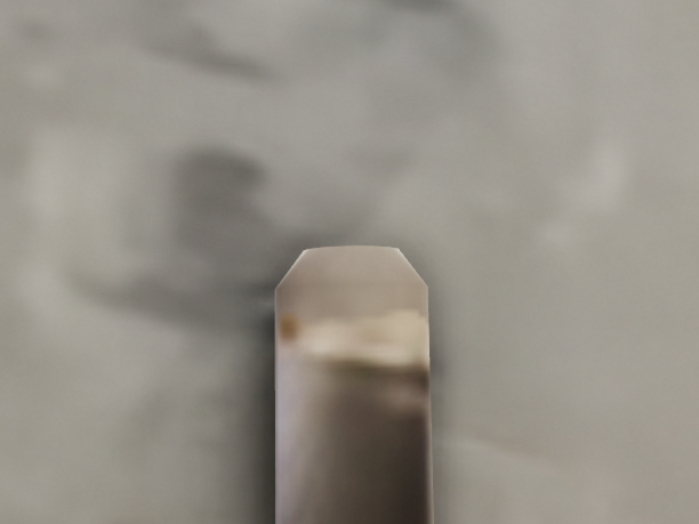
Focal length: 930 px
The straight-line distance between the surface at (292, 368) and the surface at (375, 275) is 1.2 centimetres.
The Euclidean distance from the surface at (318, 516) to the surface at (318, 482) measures 0.3 centimetres.
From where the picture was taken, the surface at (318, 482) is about 8.8 centimetres away.
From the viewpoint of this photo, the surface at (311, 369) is 8.9 centimetres away.
